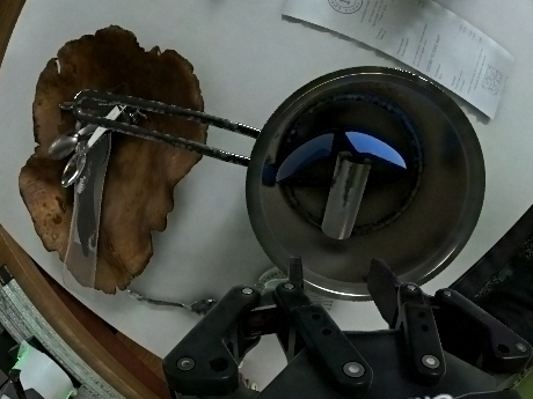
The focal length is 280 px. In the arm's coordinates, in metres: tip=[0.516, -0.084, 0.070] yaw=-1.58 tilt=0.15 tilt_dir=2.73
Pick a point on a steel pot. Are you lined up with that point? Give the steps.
Steel pot: at (395, 111)
Going straight down, the gripper lands at: (323, 200)
Gap right in the image ≈ 0.062 m
Gap up in the image ≈ 0.101 m
Image right, in the arm's axes = (cos(yaw), sin(yaw)) = (cos(-1.58), sin(-1.58)) = (-0.009, -1.000)
Image up, in the arm's axes = (-sin(yaw), cos(yaw)) = (1.000, -0.009)
Move = gap right × image right + gap up × image up = 0.062 × (-0.009, -1.000) + 0.101 × (1.000, -0.009) = (0.100, -0.063) m
Target = tip + move = (0.516, -0.084) + (0.100, -0.063) = (0.616, -0.147) m
Distance to move = √(0.100² + (-0.063)²) = 0.118 m
Lined up (within 0.02 m)? 0.118 ≥ 0.02, so no
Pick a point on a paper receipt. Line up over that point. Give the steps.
Paper receipt: at (414, 39)
Going straight down, the gripper lands at: (323, 200)
Gap right in the image ≈ 0.075 m
Gap up in the image ≈ 0.180 m
Image right, in the arm's axes = (cos(yaw), sin(yaw)) = (cos(-1.58), sin(-1.58)) = (-0.009, -1.000)
Image up, in the arm's axes = (-sin(yaw), cos(yaw)) = (1.000, -0.009)
Move = gap right × image right + gap up × image up = 0.075 × (-0.009, -1.000) + 0.180 × (1.000, -0.009) = (0.179, -0.077) m
Target = tip + move = (0.516, -0.084) + (0.179, -0.077) = (0.695, -0.161) m
Distance to move = √(0.179² + (-0.077)²) = 0.195 m
Lined up to begin with (within 0.02 m)? 0.195 ≥ 0.02, so no
